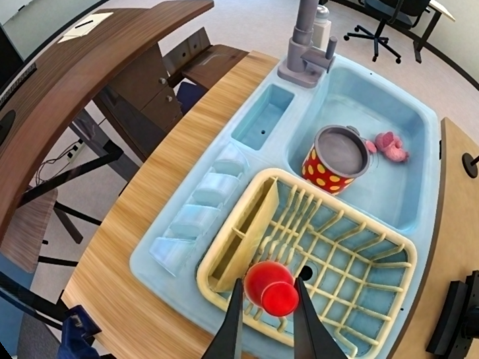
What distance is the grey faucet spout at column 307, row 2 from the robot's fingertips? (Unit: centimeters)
24 centimeters
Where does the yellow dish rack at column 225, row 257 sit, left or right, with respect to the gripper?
left
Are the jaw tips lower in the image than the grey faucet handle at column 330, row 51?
yes
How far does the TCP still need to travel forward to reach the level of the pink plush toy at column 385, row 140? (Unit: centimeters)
18 centimeters
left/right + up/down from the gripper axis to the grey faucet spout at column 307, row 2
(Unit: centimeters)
right 5 centimeters, up 18 centimeters
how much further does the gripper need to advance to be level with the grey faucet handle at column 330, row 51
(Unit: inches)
6 inches
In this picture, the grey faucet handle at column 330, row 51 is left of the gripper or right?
right
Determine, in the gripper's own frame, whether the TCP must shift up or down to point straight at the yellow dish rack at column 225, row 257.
down
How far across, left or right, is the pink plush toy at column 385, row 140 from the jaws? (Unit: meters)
right 0.17 meters
